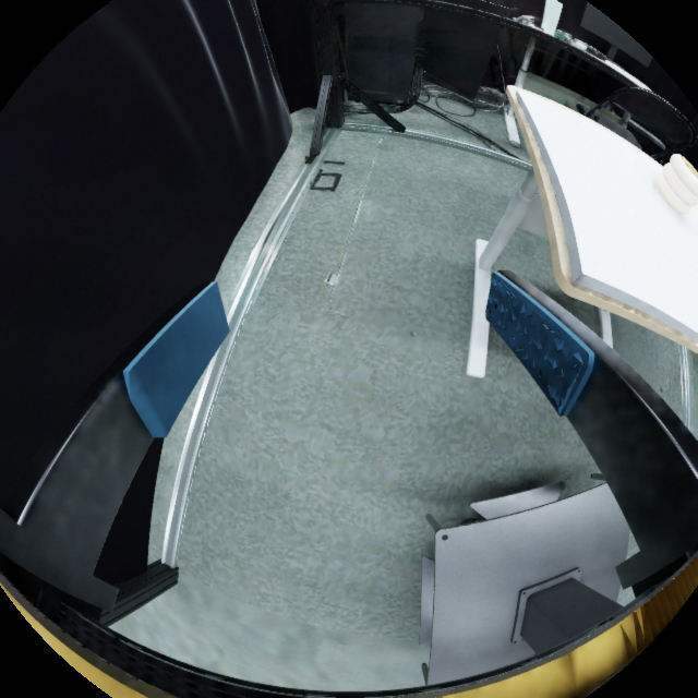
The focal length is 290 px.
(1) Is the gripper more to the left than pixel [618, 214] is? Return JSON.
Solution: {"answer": true}
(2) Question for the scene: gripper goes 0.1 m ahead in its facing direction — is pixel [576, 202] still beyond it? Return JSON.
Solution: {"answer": true}
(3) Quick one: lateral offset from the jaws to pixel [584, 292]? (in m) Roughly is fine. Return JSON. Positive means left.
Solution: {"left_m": -0.26}
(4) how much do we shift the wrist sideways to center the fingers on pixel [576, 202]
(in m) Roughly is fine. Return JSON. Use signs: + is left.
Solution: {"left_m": -0.29}
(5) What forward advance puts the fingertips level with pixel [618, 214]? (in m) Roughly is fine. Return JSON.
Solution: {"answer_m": 0.22}
